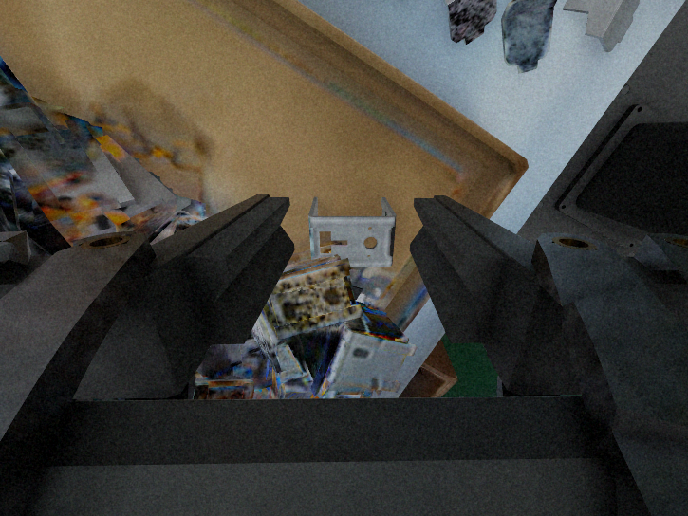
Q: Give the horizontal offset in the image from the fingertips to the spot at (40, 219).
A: 125 millimetres to the left.
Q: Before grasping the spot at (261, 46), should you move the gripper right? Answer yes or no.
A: No.
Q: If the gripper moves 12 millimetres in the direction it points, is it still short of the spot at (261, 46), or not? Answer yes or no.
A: Yes.
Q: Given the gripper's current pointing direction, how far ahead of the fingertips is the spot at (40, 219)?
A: 6 millimetres.
